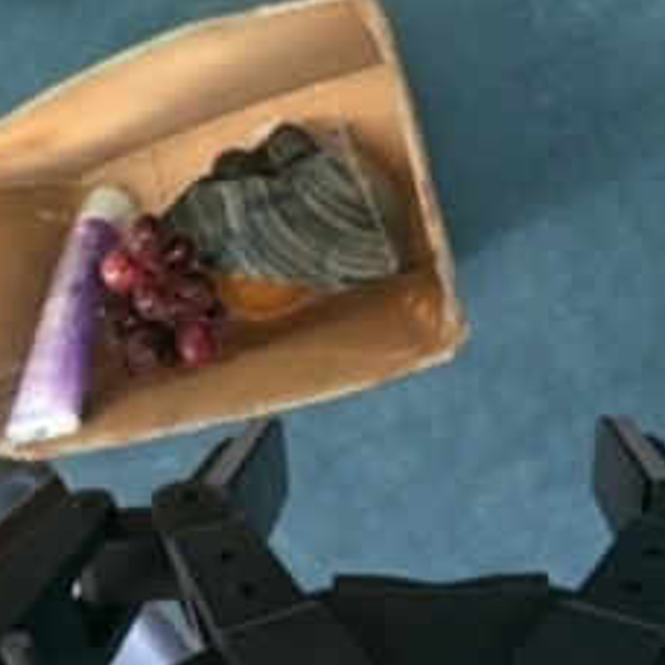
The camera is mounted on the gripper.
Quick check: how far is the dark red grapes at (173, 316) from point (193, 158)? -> 0.124 meters
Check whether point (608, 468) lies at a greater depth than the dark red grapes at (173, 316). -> No
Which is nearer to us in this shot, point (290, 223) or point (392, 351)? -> Point (392, 351)
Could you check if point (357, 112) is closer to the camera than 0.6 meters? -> Yes
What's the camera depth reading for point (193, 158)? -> 0.363 meters
